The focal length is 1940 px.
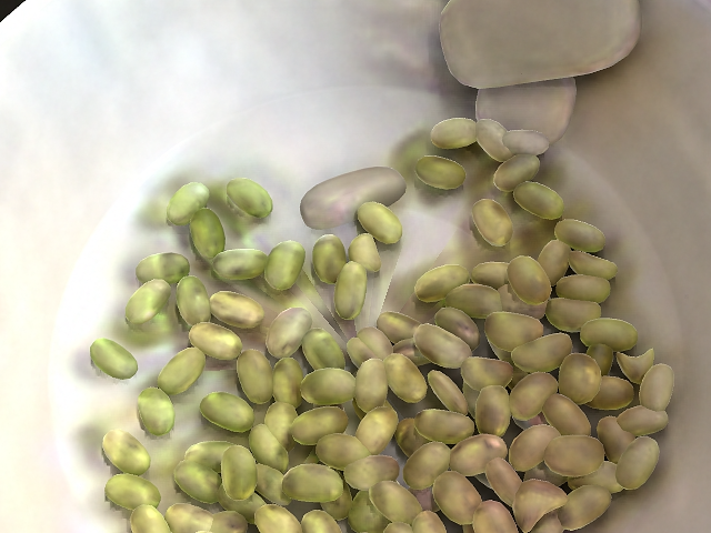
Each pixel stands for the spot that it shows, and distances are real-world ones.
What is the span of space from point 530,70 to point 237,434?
4.01 inches

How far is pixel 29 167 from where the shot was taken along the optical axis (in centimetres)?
42.1

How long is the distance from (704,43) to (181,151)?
0.385 ft

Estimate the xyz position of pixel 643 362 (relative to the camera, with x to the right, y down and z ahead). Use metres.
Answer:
(0.060, 0.020, 0.400)

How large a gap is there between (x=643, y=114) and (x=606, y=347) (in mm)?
54

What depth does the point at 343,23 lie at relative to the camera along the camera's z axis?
440 millimetres

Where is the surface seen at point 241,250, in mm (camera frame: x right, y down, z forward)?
(-25, -4, 421)

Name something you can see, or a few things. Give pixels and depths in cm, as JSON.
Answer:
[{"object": "shelled bean", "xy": [284, 277], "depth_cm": 41.8}, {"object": "shelled beans", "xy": [559, 423], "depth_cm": 39.3}]

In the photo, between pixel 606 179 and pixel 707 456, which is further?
pixel 606 179

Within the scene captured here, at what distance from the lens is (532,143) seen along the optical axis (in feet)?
1.394

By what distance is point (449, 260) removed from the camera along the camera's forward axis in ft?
1.385

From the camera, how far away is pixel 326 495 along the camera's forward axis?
0.389 m

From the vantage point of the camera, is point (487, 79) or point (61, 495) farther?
point (487, 79)

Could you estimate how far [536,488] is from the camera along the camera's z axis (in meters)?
0.385

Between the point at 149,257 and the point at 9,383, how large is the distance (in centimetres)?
4.2

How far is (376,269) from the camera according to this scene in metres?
0.419

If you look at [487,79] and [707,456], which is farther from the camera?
[487,79]

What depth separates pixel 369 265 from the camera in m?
0.418
